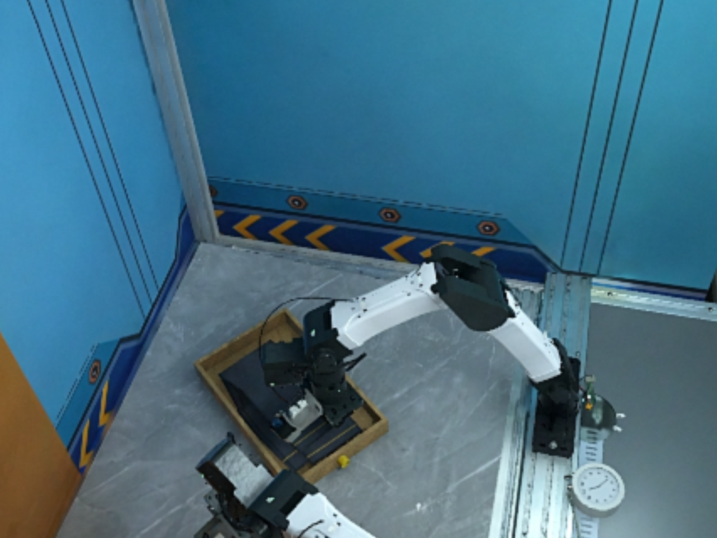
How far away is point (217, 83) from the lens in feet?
5.393

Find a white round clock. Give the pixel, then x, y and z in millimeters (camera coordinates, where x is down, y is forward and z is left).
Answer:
(594, 490), at (361, 1508, -386)

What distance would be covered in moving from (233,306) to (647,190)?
0.818 meters

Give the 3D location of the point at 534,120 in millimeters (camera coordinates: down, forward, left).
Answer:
(-255, 1548, -301)

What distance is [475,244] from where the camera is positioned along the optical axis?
182.9cm

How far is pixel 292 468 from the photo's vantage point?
5.146 ft

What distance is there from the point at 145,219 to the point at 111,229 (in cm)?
13.7

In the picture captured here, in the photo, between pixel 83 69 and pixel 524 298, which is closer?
pixel 83 69

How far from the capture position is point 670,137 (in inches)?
59.51

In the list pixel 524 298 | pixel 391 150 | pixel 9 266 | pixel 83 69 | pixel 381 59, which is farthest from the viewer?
pixel 524 298

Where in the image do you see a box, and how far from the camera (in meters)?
(229, 350), 1.718 meters

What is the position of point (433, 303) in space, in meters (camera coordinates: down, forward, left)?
(0.050, 1.319, -0.108)

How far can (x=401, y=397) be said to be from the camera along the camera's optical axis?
1.665 metres

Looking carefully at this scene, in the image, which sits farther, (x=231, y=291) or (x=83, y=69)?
(x=231, y=291)

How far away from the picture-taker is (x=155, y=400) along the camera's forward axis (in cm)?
168.0

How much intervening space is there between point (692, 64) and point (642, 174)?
24.5 centimetres

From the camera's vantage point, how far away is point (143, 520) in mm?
1531

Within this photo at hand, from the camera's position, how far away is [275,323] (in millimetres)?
1758

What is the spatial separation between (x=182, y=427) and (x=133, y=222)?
0.383m
